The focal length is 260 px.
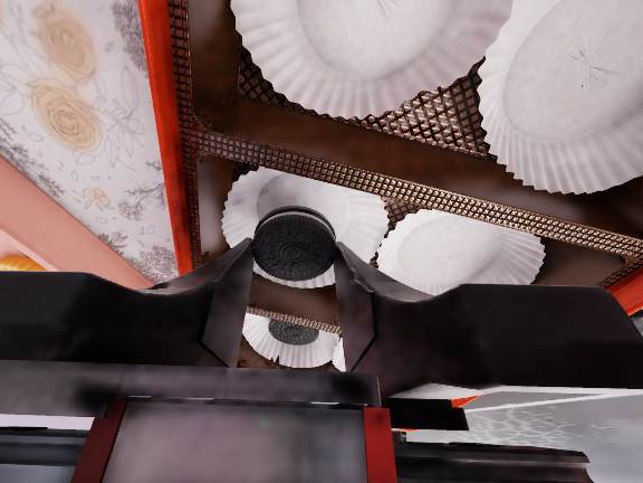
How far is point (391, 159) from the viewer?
116mm

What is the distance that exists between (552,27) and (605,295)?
0.125 metres

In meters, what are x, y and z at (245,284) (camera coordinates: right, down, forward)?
(-0.039, 0.021, 0.127)

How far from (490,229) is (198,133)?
0.559 ft

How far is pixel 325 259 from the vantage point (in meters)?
0.146

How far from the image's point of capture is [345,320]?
11.9cm

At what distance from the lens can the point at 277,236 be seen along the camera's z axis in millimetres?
133

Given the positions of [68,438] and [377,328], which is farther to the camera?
[377,328]

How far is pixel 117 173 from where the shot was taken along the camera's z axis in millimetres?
160

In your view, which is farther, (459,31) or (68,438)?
(459,31)

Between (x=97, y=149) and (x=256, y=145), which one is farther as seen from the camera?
(x=97, y=149)

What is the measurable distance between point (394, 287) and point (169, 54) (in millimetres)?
103

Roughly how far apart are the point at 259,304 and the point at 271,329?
0.079 m

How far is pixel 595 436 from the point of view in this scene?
14.11 inches

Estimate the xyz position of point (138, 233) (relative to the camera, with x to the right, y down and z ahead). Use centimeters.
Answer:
(-14.5, -0.6, 19.2)

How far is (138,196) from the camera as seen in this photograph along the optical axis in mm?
171

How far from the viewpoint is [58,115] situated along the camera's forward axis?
0.138 m
